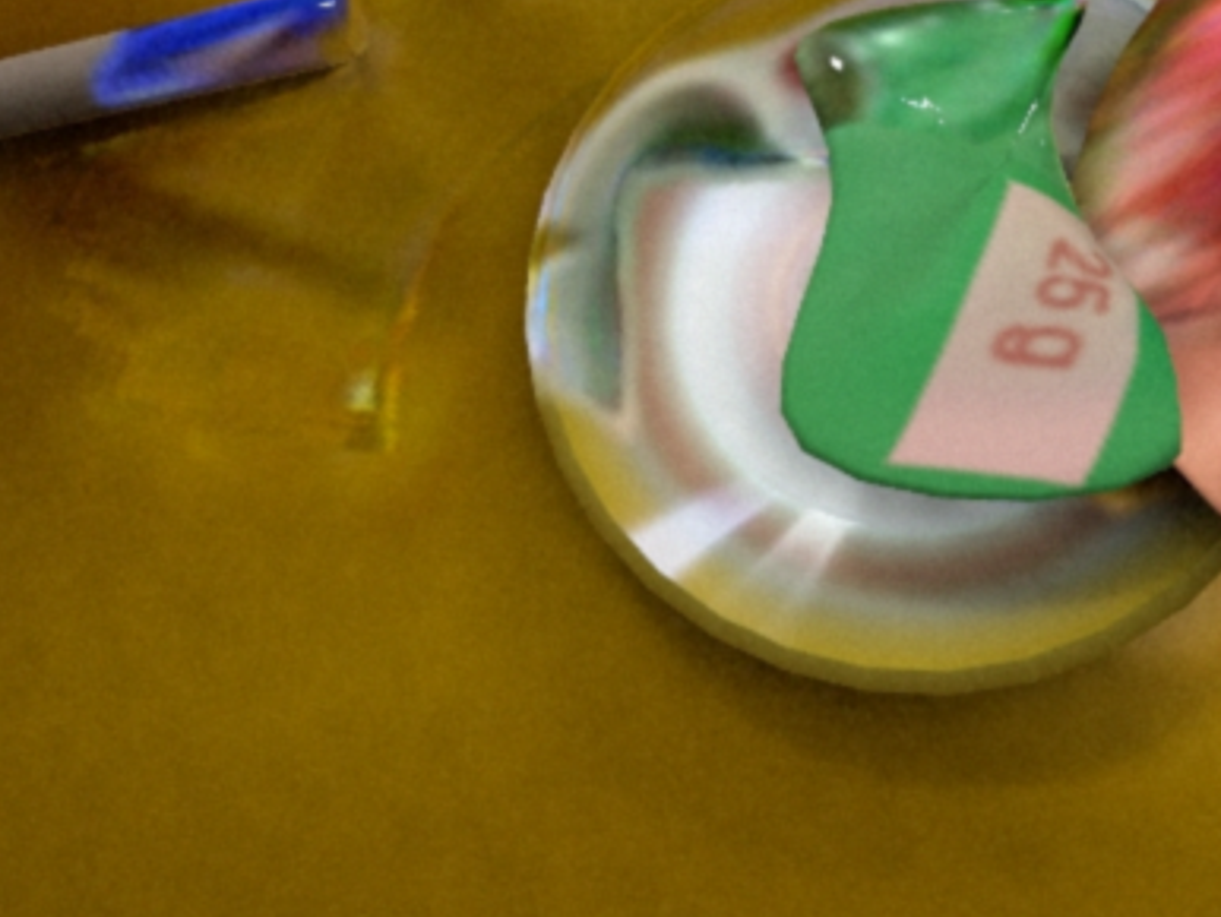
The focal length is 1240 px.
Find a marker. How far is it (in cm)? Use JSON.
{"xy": [39, 99], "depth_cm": 31.7}
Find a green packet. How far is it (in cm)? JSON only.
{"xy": [950, 257], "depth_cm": 22.6}
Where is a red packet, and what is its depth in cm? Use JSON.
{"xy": [1159, 162], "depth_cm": 22.4}
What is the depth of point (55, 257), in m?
0.323
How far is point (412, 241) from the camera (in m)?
0.300
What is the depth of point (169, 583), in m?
0.294
